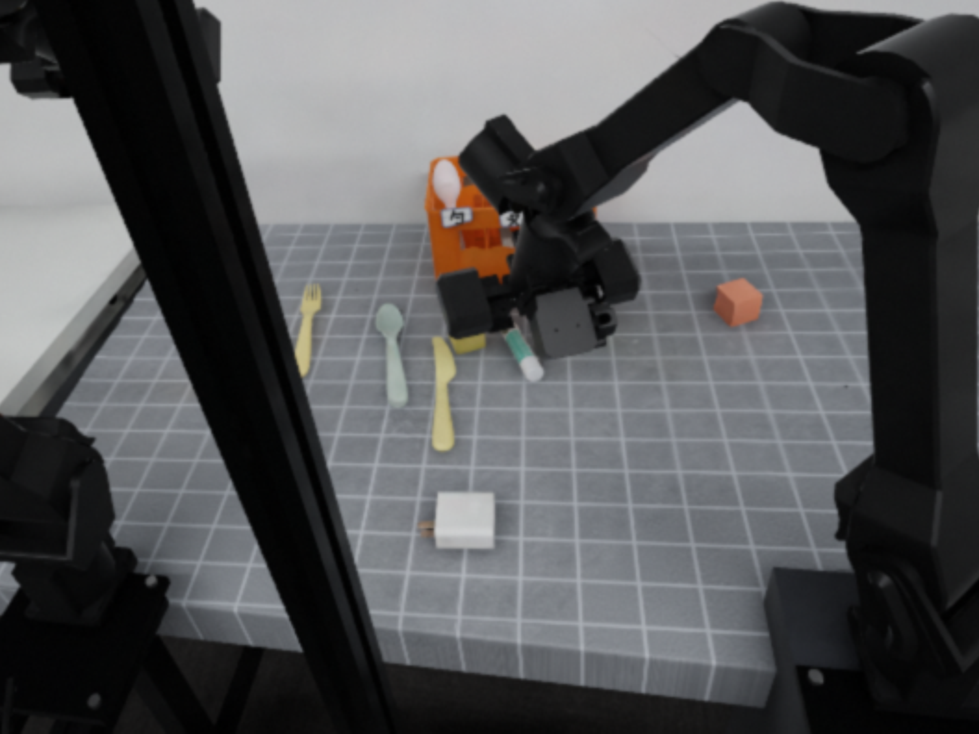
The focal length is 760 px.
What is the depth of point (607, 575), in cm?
62.9
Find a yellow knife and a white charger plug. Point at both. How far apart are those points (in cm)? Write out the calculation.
Yellow knife: pixel (444, 369), depth ≈ 84.0 cm
White charger plug: pixel (470, 529), depth ≈ 64.8 cm
Gap in the image plane ≈ 11.6 cm
Depth gap = 84.0 − 64.8 = 19.2 cm
Distance = √(gap in the image plane² + depth gap²) = √(11.6² + 19.2²) = 22.4 cm
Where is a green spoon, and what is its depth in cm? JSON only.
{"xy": [395, 379], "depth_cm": 83.3}
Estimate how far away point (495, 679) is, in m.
1.292
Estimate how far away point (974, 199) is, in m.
0.353
